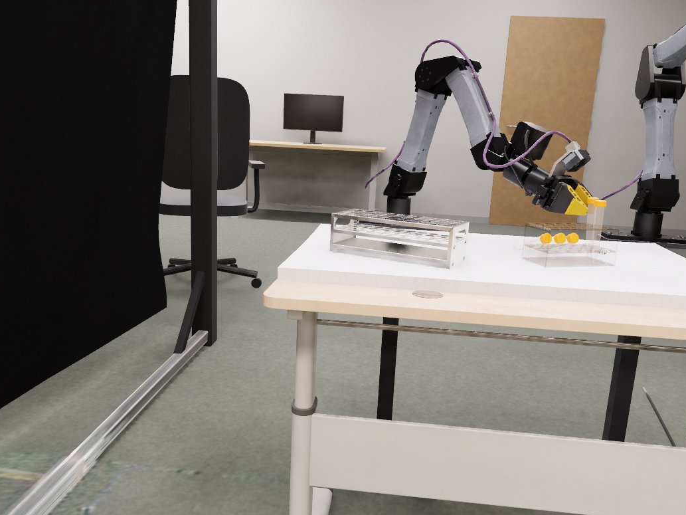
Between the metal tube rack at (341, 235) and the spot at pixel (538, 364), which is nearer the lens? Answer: The metal tube rack at (341, 235).
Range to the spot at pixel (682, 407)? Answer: About 204.7 centimeters.
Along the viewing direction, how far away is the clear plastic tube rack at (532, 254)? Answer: About 110.3 centimeters.
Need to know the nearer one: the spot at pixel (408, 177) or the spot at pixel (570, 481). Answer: The spot at pixel (570, 481).
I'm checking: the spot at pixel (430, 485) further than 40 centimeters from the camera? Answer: Yes.
